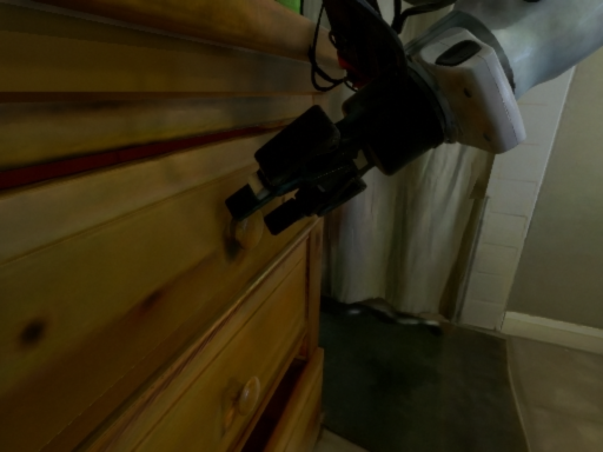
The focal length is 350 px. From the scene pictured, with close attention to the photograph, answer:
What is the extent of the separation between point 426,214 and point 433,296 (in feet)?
0.98

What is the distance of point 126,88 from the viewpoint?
199mm

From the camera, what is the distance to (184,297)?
26.5 cm

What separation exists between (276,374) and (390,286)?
75.0 centimetres

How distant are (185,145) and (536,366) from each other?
124.0 centimetres

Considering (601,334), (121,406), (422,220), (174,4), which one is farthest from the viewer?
(601,334)

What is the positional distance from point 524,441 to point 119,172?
1.10 m

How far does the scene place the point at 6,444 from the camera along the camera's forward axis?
158mm

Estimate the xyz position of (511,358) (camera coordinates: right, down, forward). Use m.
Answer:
(0.698, 0.440, 1.149)

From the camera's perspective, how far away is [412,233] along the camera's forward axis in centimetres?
108.9

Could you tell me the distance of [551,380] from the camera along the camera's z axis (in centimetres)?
106.2

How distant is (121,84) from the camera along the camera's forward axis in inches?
7.69

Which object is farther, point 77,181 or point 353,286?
point 353,286

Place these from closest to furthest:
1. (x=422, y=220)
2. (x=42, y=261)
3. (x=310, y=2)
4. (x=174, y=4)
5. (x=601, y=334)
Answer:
(x=42, y=261) < (x=174, y=4) < (x=310, y=2) < (x=422, y=220) < (x=601, y=334)

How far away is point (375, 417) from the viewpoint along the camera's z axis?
925 millimetres

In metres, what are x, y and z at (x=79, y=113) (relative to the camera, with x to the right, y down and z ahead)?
(-0.122, -0.062, 0.191)

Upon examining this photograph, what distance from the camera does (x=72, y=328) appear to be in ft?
0.59

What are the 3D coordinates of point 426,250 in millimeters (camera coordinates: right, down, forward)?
(402, 77, 1108)

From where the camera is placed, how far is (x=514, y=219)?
112.4 centimetres

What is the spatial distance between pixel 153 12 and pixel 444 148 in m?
0.96

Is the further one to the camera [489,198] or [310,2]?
[489,198]

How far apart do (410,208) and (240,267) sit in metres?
0.83

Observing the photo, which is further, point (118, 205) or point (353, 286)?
point (353, 286)
